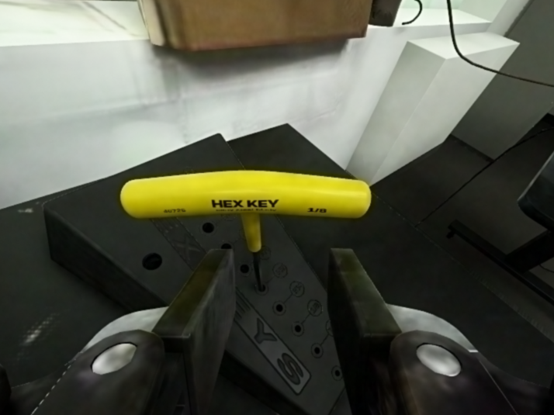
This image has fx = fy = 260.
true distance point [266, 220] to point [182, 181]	4.4 inches
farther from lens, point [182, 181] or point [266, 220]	Point [266, 220]
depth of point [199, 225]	6.7 inches
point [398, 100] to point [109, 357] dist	46.7 inches
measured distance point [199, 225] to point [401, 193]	58.3 inches
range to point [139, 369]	1.3 inches
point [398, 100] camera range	39.7 inches
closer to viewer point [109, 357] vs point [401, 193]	Point [109, 357]
